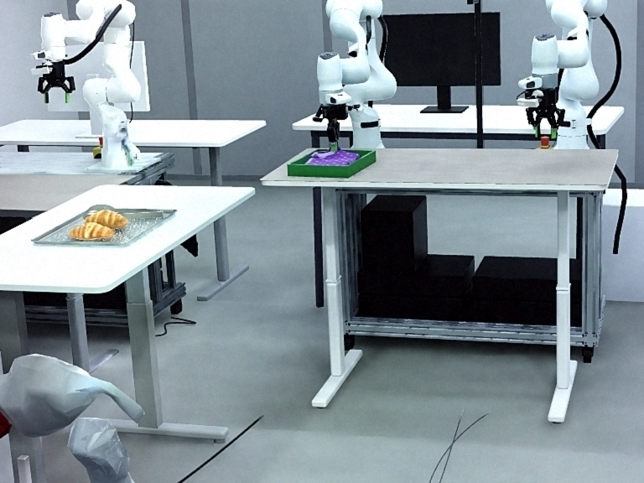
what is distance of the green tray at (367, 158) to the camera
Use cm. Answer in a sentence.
The distance between the lens and the green tray at (367, 158) is 451 cm.

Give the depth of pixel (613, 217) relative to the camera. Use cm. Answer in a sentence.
Pixel (613, 217) appears at a camera distance of 555 cm.

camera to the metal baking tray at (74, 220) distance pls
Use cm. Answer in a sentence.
In camera coordinates, the metal baking tray at (74, 220) has a depth of 391 cm.

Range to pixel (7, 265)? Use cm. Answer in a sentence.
Seen from the camera, pixel (7, 265) lies at a depth of 345 cm.

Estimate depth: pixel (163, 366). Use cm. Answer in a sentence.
Seen from the camera, pixel (163, 366) lies at a depth of 511 cm.

